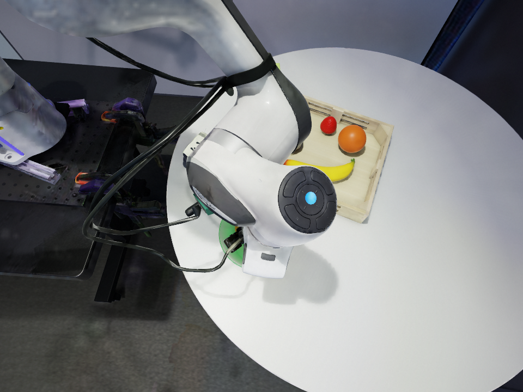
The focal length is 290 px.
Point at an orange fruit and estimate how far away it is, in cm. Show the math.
Pixel: (356, 136)
Endpoints: (337, 138), (366, 138)
Size in the image = 366 - 337 = 29 px
Real size ~ 7.1 cm
Depth = focal length * real size / size in the image = 290 * 7.1 / 29 = 71.0 cm
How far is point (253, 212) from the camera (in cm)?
31.5
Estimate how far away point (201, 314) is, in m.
1.26
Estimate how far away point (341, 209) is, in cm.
65.9
